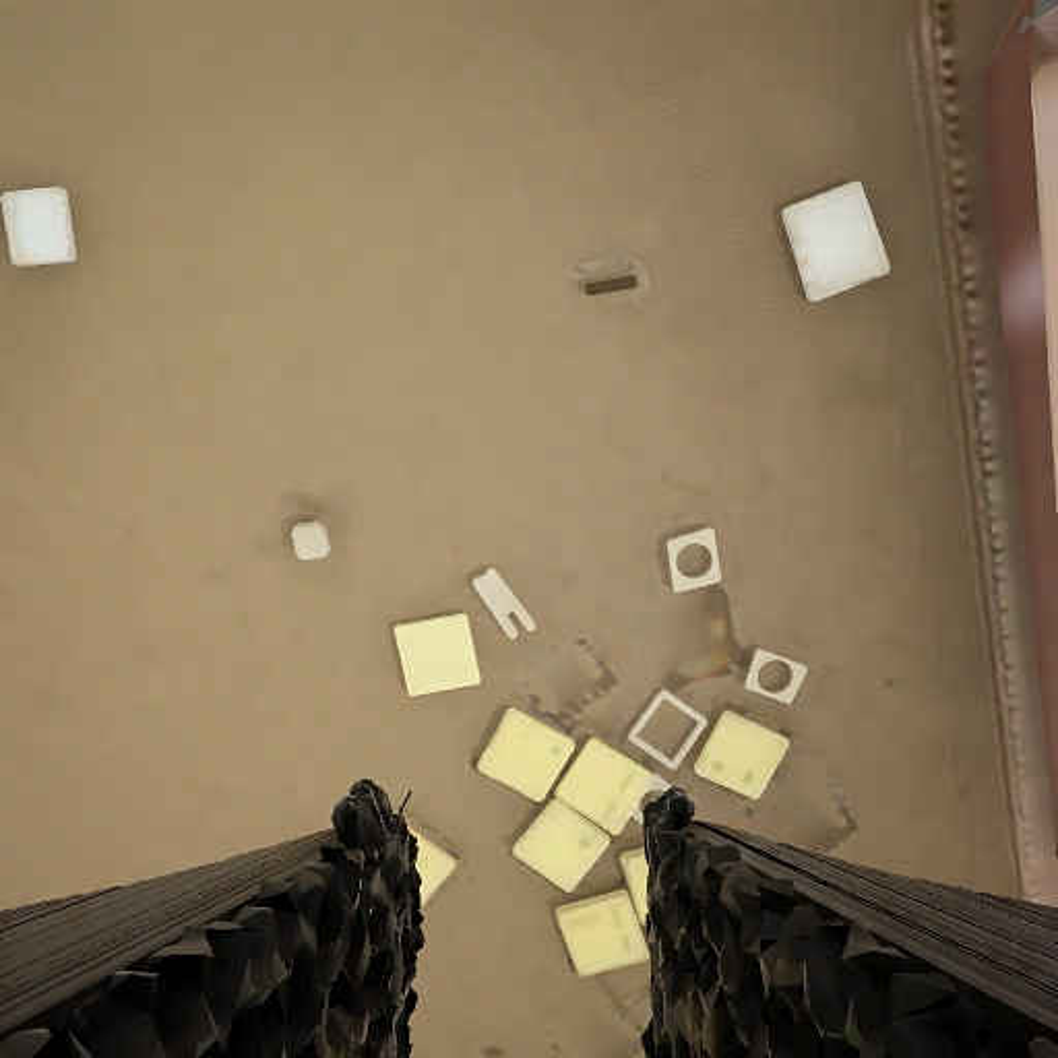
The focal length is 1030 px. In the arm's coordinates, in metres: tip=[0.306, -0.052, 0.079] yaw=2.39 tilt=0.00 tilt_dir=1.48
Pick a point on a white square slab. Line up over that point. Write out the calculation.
White square slab: pixel (44, 224)
Going straight down, the gripper lands at: (527, 575)
Gap right in the image ~ -0.083 m
Gap up in the image ~ 0.063 m
Image right, in the arm's axes = (cos(yaw), sin(yaw)) = (cos(2.39), sin(2.39)) = (-0.731, 0.683)
Image up, in the arm's axes = (-sin(yaw), cos(yaw)) = (-0.683, -0.731)
Move = gap right * image right + gap up * image up = -0.083 * (-0.731, 0.683) + 0.063 * (-0.683, -0.731) = (0.018, -0.103) m
Goal = tip + move = (0.306, -0.052) + (0.018, -0.103) = (0.324, -0.155) m
Length of the move = sqrt(0.018**2 + (-0.103)**2) = 0.105 m
Lined up before moving (within 0.02 m)? 0.105 >= 0.02, so no
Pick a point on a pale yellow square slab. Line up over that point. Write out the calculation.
Pale yellow square slab: pixel (430, 645)
Going straight down, the gripper lands at: (527, 575)
Gap right in the image ~ -0.018 m
Gap up in the image ~ -0.013 m
Image right, in the arm's axes = (cos(yaw), sin(yaw)) = (cos(2.39), sin(2.39)) = (-0.731, 0.683)
Image up, in the arm's axes = (-sin(yaw), cos(yaw)) = (-0.683, -0.731)
Move = gap right * image right + gap up * image up = -0.018 * (-0.731, 0.683) + (-0.013) * (-0.683, -0.731) = (0.022, -0.003) m
Goal = tip + move = (0.306, -0.052) + (0.022, -0.003) = (0.328, -0.055) m
Length of the move = sqrt(0.022**2 + (-0.003)**2) = 0.022 m
Lined up before moving (within 0.02 m)? 0.022 >= 0.02, so no
